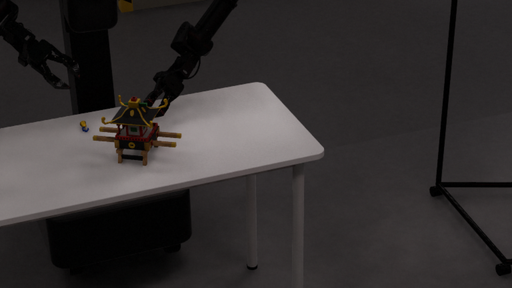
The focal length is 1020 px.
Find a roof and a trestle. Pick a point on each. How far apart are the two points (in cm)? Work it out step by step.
Roof: pixel (145, 116), depth ≈ 327.3 cm
Trestle: pixel (144, 156), depth ≈ 329.9 cm
Difference across the image ≈ 12.9 cm
Depth difference = 329.9 − 327.3 = 2.6 cm
Straight-line distance = √(difference across the image² + depth difference²) = √(12.9² + 2.6²) = 13.2 cm
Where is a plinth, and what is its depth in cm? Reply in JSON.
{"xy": [143, 145], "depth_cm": 328.2}
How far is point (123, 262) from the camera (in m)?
4.197
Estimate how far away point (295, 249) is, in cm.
356.5
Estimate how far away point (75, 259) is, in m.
3.976
